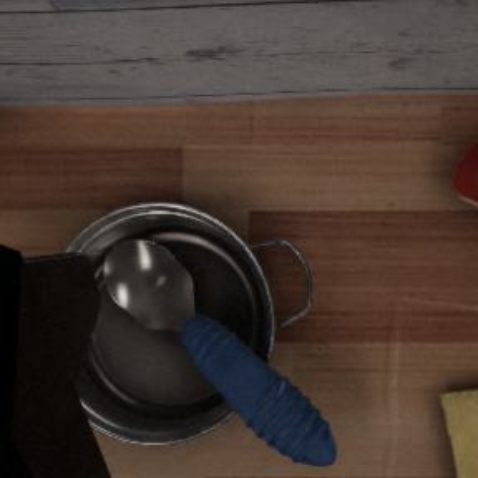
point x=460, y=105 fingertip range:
0.25 m
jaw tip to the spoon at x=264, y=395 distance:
0.18 m
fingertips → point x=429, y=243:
0.23 m
